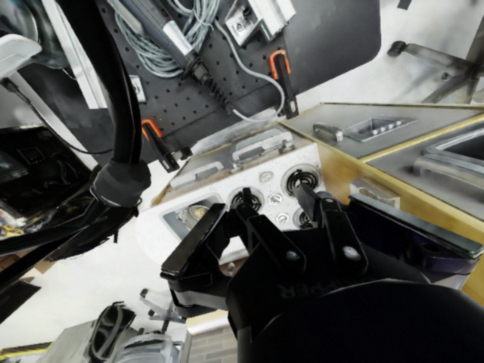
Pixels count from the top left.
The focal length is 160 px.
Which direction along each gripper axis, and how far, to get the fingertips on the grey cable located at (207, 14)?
Left: 7.9 centimetres, then up: 21.0 centimetres, then forward: 14.6 centimetres.
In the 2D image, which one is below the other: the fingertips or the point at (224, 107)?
The fingertips.
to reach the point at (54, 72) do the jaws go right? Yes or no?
No.
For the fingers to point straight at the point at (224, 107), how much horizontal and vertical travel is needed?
Left: 6.1 centimetres, then up: 9.0 centimetres.
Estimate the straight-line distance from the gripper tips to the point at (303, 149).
38.3 centimetres.
